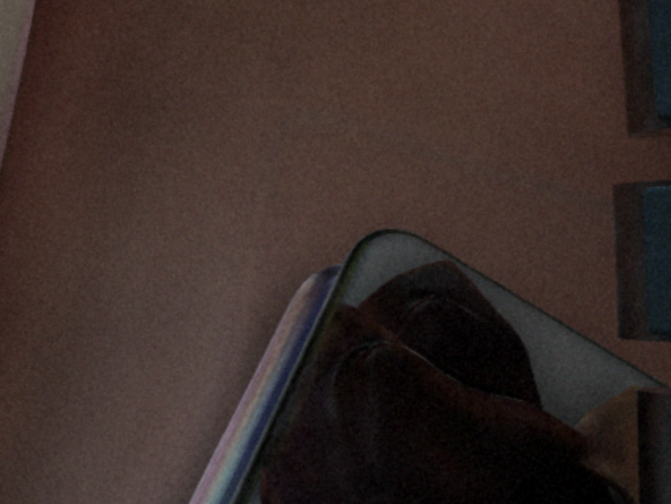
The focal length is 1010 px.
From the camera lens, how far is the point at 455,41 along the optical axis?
32.3 cm

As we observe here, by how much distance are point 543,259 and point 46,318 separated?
0.140m

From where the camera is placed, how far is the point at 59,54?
25.2 centimetres

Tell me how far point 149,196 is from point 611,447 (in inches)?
4.51

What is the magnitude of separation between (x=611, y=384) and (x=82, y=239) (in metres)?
0.120

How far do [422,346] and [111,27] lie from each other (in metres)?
0.127

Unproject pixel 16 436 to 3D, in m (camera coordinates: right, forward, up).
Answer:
(-0.063, 0.196, -0.037)

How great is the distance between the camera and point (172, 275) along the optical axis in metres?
0.231

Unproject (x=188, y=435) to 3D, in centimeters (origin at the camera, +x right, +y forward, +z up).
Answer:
(-3.1, 21.2, -3.8)

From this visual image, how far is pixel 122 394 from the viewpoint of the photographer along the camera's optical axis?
210mm

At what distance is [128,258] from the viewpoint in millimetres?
229

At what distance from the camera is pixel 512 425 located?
0.622 ft

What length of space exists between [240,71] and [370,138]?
0.040 m

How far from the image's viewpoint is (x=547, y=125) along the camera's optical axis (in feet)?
1.047

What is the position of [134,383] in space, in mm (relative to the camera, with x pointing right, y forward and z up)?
(-43, 213, -28)

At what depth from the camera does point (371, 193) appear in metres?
0.272

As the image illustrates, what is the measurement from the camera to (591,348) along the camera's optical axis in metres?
0.233
